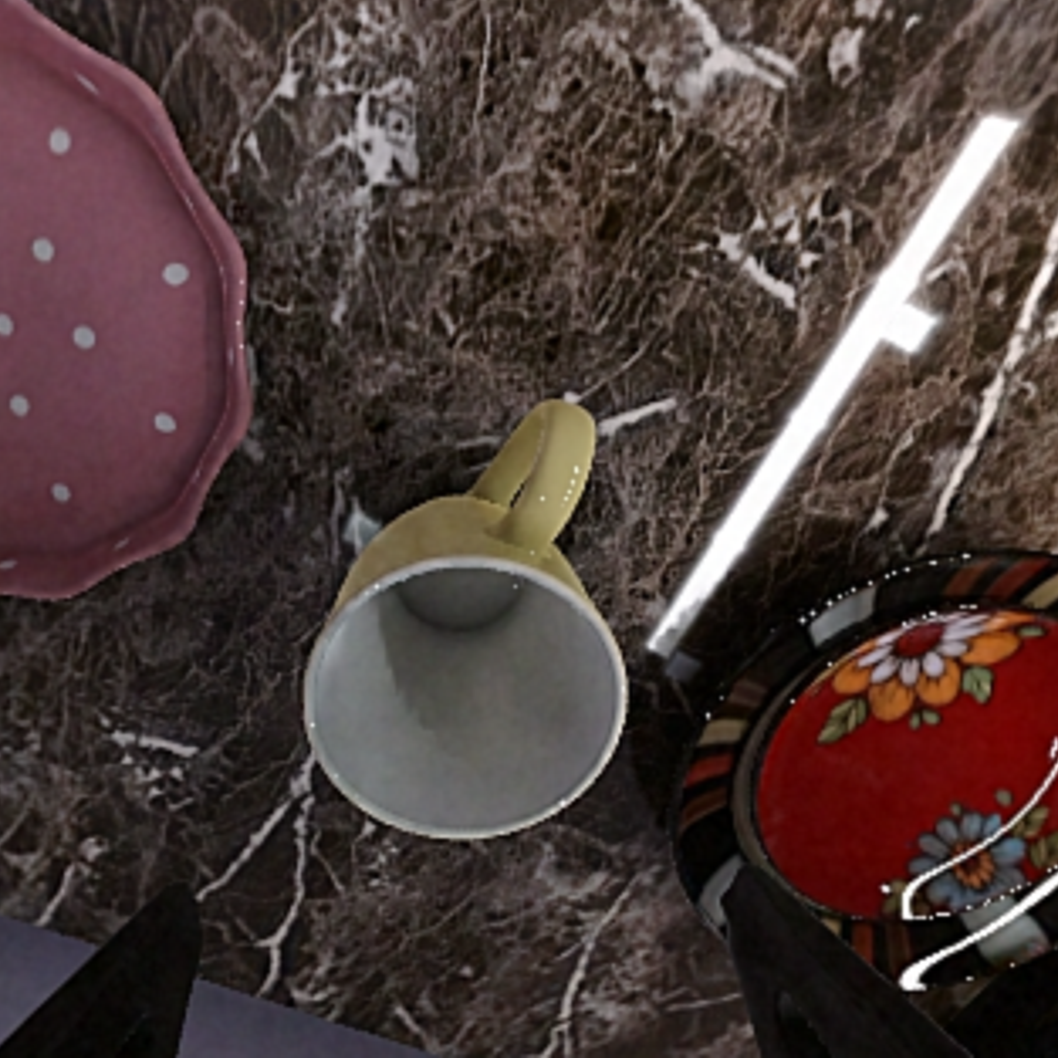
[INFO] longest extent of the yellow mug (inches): 3.7
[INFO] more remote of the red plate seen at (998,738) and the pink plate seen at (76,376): red plate
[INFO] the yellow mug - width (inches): 2.7
